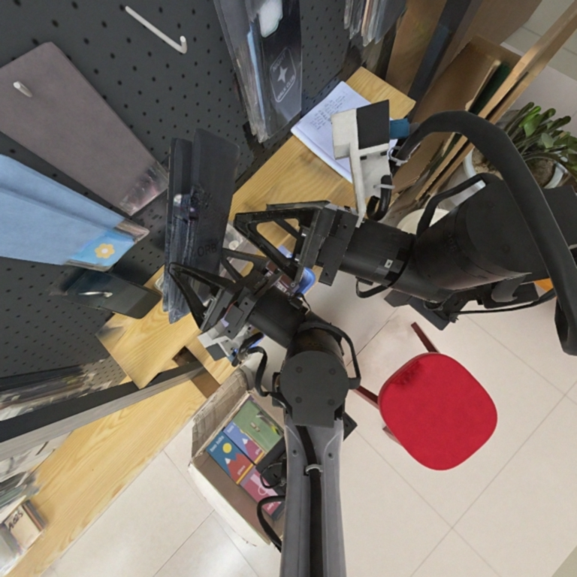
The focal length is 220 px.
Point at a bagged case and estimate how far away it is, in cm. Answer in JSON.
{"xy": [110, 164], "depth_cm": 30.5}
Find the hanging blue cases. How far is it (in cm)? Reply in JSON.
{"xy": [42, 212], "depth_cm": 26.5}
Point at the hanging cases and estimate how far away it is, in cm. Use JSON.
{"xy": [269, 36], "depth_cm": 26.5}
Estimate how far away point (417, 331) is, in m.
0.816
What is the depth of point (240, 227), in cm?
20.0
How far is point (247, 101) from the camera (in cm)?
35.1
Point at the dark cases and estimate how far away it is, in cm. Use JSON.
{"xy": [189, 168], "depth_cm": 21.2}
